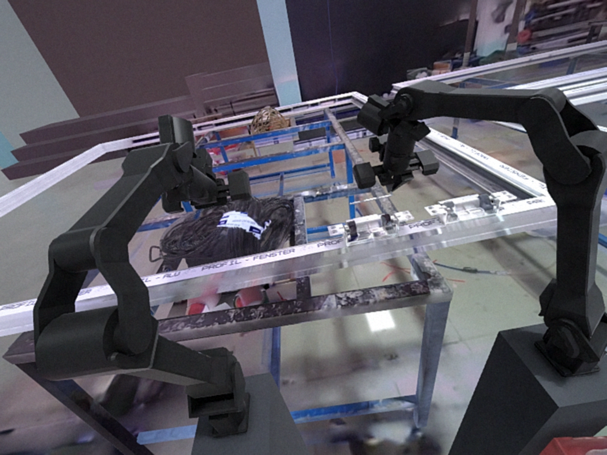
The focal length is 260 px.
[request] I want to know how far the point at column 161, row 254 is from the camera.
[A] 942 millimetres
[B] 468 millimetres
[C] 1895 millimetres
[reply] [A] 942 millimetres
[request] Compared with the point at column 285, row 226, is the point at column 58, row 242 closer to the camera?
[A] Yes
[B] No
[reply] [A] Yes
[request] Does the point at column 390, row 165 lie farther from the camera than the point at column 454, row 97?
[A] Yes
[B] No
[reply] [A] Yes
